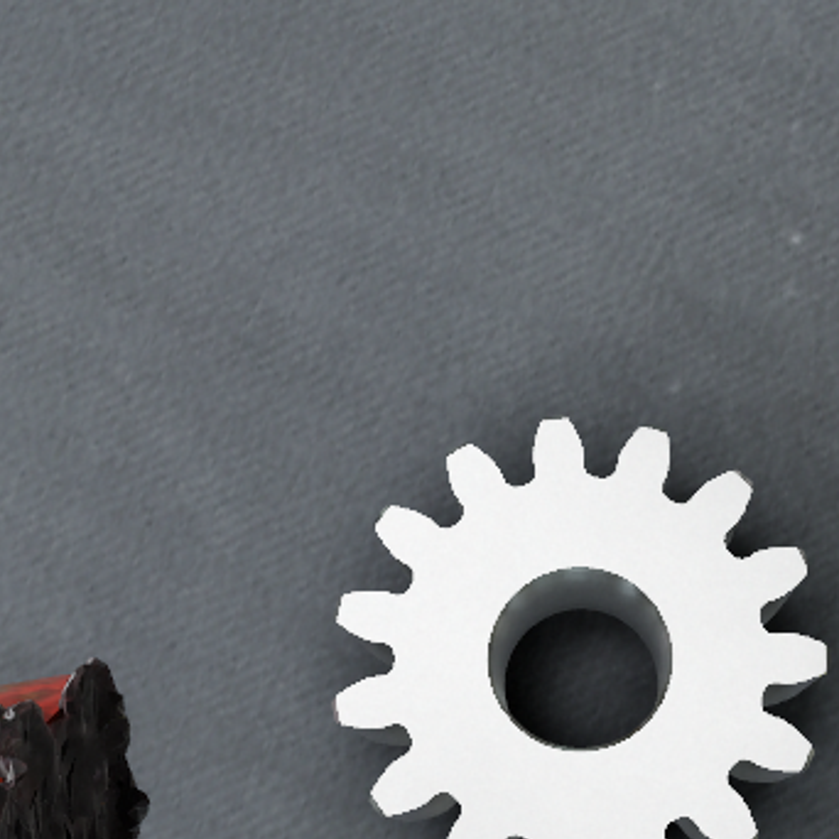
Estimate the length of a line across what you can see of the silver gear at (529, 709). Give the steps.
Actual span ~ 3.7 cm
Endpoints: (402, 819), (733, 535)
Span in pixels = sqrt((733 - 402)**2 + (819 - 535)**2) = 436 px
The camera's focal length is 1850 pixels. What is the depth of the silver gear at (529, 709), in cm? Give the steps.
Distance = focal length * actual span / span in pixels = 1850 * 3.7 / 436 = 15.7 cm
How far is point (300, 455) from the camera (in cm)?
18.4
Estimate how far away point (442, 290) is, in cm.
18.7
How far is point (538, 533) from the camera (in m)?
0.157
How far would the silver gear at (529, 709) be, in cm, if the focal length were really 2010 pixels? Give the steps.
Distance = focal length * actual span / span in pixels = 2010 * 3.7 / 436 = 17.1 cm
